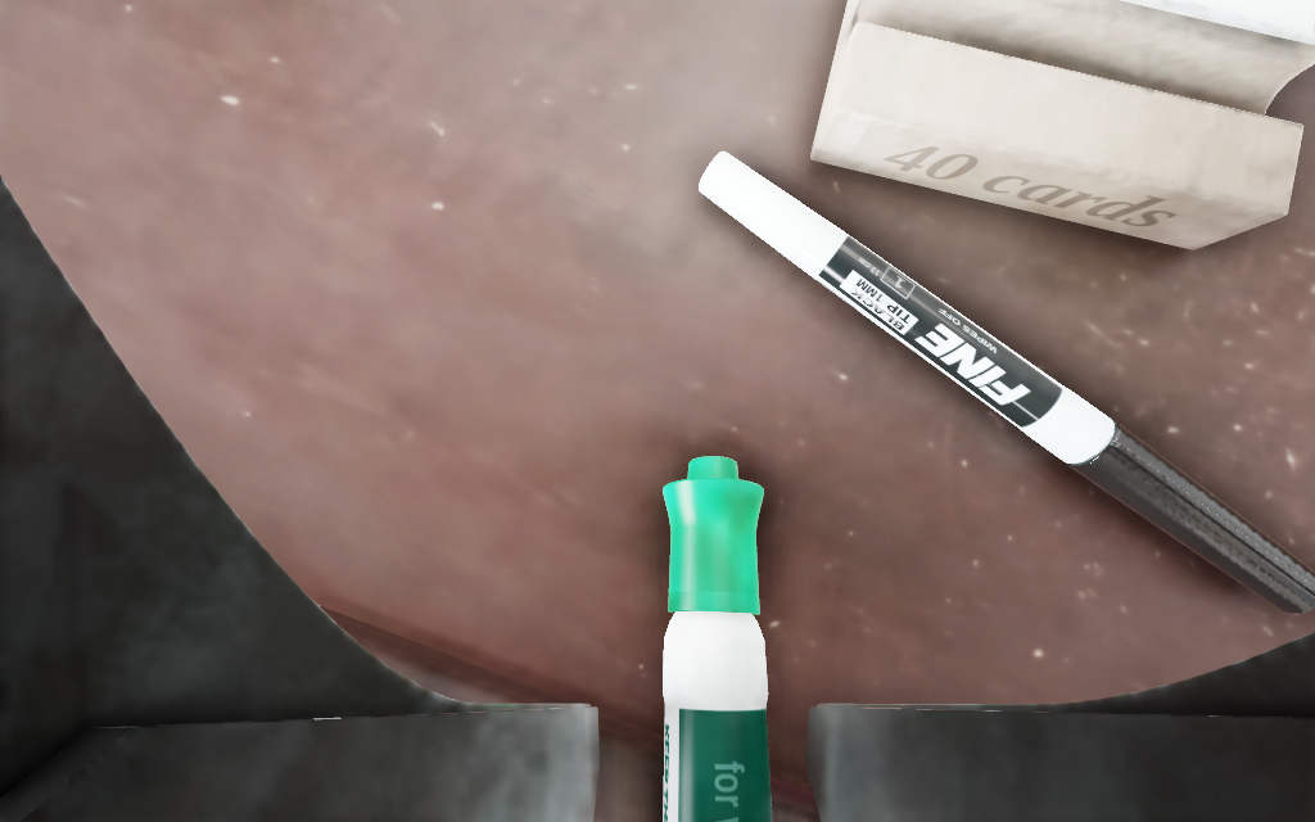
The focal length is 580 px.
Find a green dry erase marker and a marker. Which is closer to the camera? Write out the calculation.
Green dry erase marker: at (728, 755), depth ~ 8.3 cm
Marker: at (959, 341), depth ~ 10.6 cm
Comparison: 8.3 < 10.6
Closer: green dry erase marker
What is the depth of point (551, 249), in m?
0.118
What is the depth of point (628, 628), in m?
0.113
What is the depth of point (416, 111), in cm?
12.0
